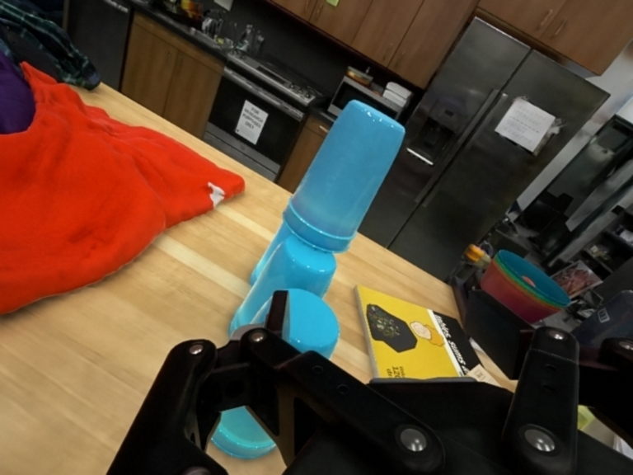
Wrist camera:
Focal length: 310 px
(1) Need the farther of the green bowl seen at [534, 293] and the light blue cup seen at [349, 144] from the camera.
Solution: the green bowl
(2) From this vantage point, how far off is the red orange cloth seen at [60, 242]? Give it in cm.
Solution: 28.1 cm
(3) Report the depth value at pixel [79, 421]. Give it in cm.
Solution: 20.6 cm
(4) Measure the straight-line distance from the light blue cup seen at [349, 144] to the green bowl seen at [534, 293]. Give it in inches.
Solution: 15.9 in
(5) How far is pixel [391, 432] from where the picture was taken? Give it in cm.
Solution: 6.3 cm
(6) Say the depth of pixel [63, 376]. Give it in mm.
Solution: 222 mm
